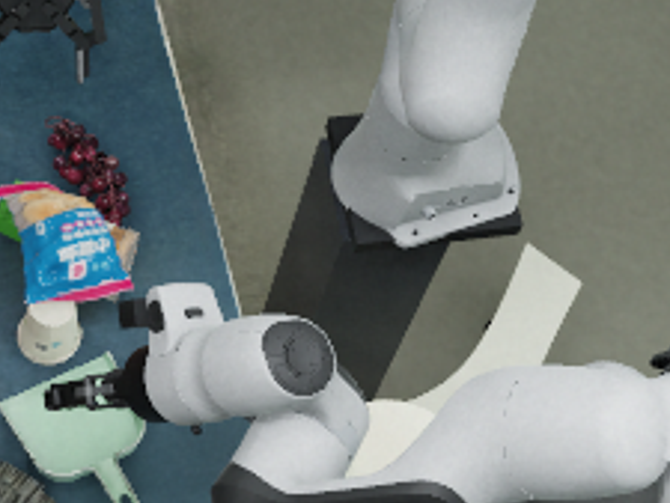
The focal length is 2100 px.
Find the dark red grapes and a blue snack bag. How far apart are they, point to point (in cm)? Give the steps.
Dark red grapes: pixel (105, 177), depth ≈ 244.5 cm
Blue snack bag: pixel (43, 209), depth ≈ 232.7 cm
Gap in the image plane ≈ 8.0 cm
Depth gap = 244.5 - 232.7 = 11.8 cm
Total distance = sqrt(gap in the image plane^2 + depth gap^2) = sqrt(8.0^2 + 11.8^2) = 14.3 cm
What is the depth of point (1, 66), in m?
2.529
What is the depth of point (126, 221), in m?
2.461
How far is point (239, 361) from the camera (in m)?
1.818
